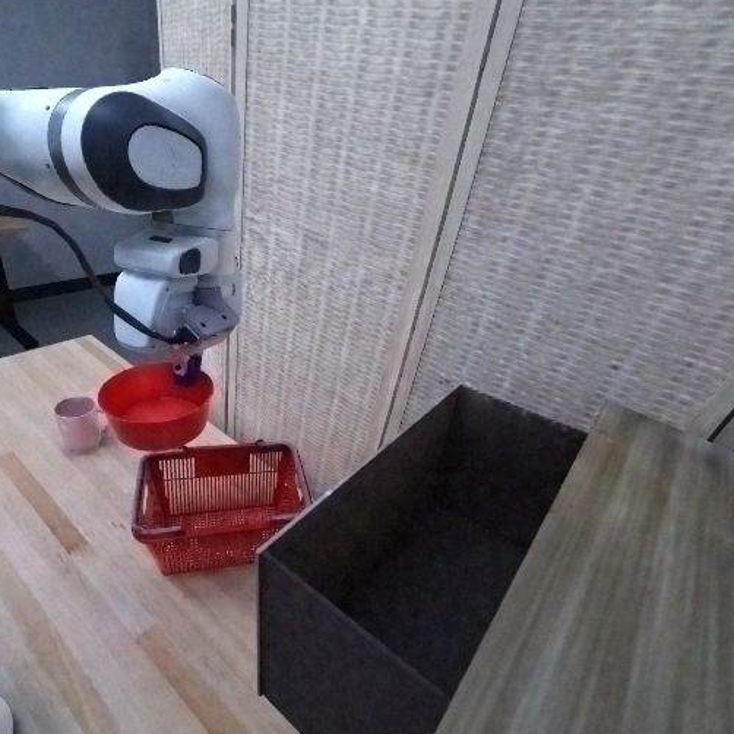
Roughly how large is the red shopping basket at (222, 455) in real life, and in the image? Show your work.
Physical span ≈ 27.6 cm
Edges: (131, 516), (309, 491)
Span in the image = √((309 − 131)² + (516 − 491)²) = 180 px
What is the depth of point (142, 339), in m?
0.410
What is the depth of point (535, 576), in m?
0.279
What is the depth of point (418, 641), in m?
0.458
